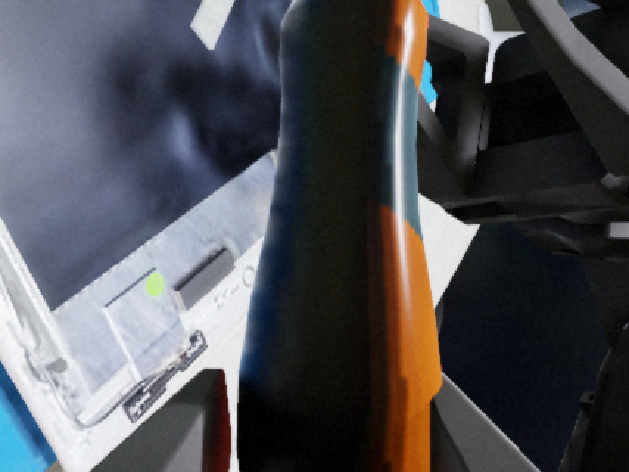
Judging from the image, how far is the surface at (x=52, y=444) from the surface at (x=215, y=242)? Roughly 9.2 cm in a straight line.
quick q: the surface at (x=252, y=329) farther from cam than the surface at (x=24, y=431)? No.
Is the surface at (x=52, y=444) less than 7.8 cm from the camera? No.
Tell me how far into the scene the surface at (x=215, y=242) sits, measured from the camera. Close to 24.4 cm.
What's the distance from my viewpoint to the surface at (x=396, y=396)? It's about 6.9 cm away.
